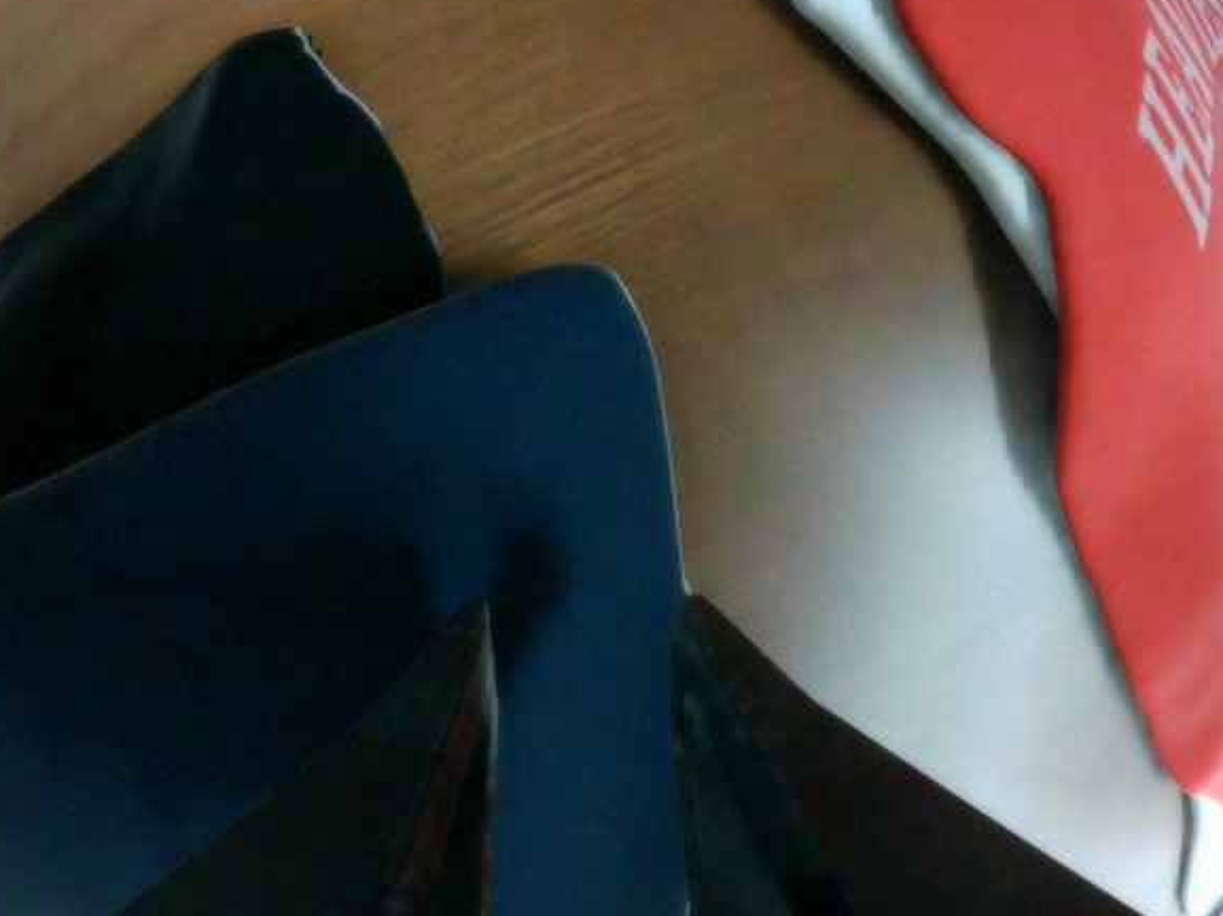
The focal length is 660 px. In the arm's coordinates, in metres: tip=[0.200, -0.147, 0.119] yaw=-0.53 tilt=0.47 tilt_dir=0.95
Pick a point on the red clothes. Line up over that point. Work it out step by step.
Red clothes: at (1088, 13)
Spot straight below the gripper: (575, 598)
Gap right in the image ≈ 0.169 m
Gap up in the image ≈ 0.167 m
Image right, in the arm's axes = (cos(yaw), sin(yaw)) = (cos(-0.53), sin(-0.53)) = (0.863, -0.506)
Image up, in the arm's axes = (-sin(yaw), cos(yaw)) = (0.506, 0.863)
Move = gap right · image right + gap up · image up = 0.169 · (0.863, -0.506) + 0.167 · (0.506, 0.863) = (0.230, 0.059) m
Goal = tip + move = (0.200, -0.147) + (0.230, 0.059) = (0.430, -0.088) m
Length of the move = √(0.230² + 0.059²) = 0.237 m
Lined up before moving (within 0.02 m)? 0.237 ≥ 0.02, so no
